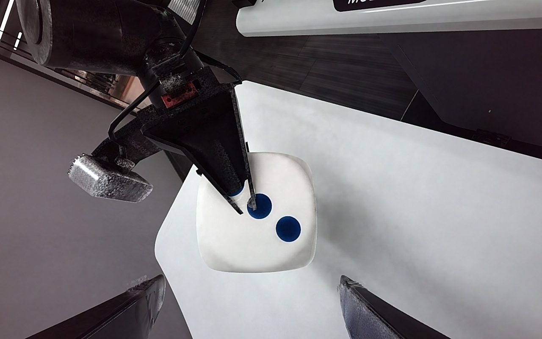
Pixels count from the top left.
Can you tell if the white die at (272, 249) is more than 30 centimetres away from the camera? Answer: No
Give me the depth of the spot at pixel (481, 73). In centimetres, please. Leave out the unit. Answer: 45.5
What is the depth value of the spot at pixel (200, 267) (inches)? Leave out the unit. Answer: 18.1
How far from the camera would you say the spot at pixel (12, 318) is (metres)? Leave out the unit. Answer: 0.600
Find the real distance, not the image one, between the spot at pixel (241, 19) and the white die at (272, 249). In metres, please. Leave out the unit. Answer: 0.463
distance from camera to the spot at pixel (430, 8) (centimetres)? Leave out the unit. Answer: 21.3
